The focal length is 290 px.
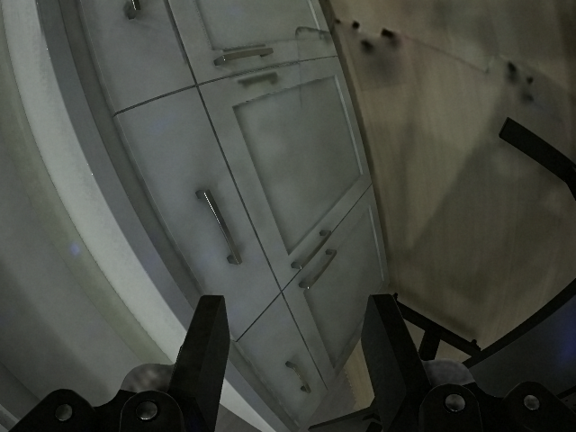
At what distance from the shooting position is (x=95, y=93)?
1.112ft

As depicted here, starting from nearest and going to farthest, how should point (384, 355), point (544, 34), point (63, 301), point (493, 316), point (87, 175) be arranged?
1. point (384, 355)
2. point (87, 175)
3. point (544, 34)
4. point (63, 301)
5. point (493, 316)

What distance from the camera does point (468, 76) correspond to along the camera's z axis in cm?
71.6

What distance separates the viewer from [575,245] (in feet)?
2.29

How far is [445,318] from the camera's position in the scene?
1269 millimetres

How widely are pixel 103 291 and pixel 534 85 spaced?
1.60 meters

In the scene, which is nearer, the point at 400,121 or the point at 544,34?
the point at 544,34

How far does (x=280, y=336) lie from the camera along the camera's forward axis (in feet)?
2.15

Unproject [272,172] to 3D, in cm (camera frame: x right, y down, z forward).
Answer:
(-3.5, -9.8, 63.4)

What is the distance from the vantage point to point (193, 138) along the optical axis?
1.527 ft

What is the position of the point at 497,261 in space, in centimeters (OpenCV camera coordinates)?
(87.1, 18.9, 96.0)

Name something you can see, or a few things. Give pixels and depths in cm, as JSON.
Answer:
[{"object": "drawer", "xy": [179, 166], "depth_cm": 44.7}, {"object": "cupboard door", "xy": [359, 272], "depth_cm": 99.7}]

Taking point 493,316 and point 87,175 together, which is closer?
point 87,175

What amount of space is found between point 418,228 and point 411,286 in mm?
355

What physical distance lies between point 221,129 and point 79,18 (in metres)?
0.34

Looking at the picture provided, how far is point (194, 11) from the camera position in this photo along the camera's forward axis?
1.427 feet

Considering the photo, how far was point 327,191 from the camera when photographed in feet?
2.66

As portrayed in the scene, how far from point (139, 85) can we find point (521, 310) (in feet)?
5.20
